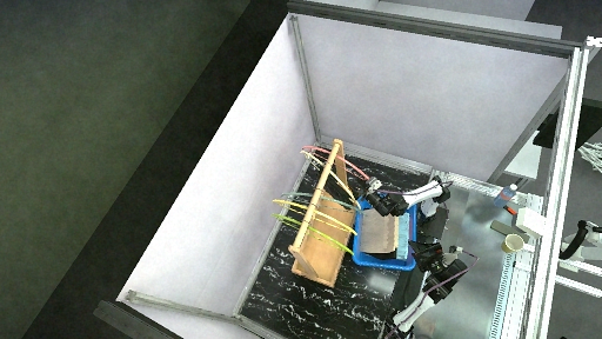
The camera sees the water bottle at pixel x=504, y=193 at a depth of 1.75 m.
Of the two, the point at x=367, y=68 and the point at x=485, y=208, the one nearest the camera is the point at x=367, y=68.
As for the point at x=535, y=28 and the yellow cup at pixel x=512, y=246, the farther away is the point at x=535, y=28.
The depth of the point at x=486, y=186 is 1.95 m.
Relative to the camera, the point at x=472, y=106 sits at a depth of 1.52 m.
